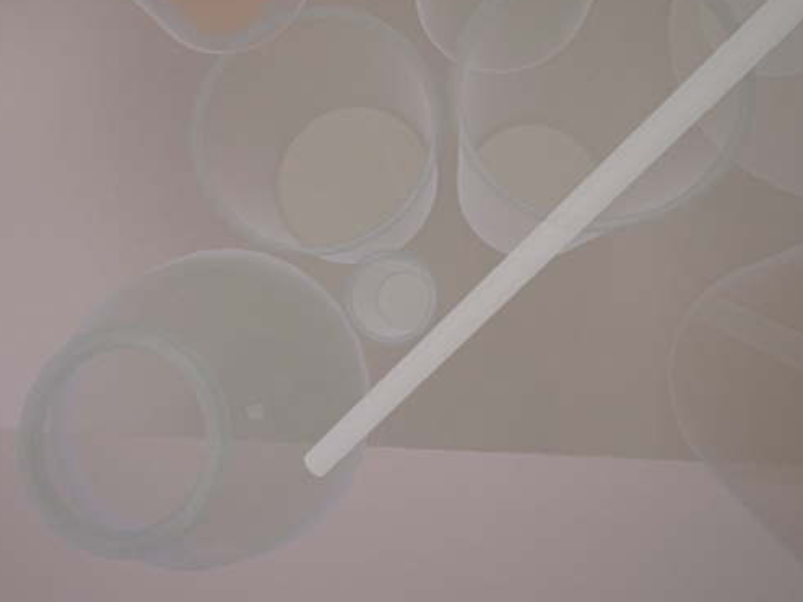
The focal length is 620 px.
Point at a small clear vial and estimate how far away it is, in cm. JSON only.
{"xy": [407, 306], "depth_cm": 16.4}
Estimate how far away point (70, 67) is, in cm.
19.0
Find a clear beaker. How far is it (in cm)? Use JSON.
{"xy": [345, 130], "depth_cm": 17.3}
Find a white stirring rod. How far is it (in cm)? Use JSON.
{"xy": [618, 170], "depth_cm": 8.0}
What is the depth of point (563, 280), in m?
0.159
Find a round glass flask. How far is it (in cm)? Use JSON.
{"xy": [130, 441], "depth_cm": 14.5}
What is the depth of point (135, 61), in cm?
18.7
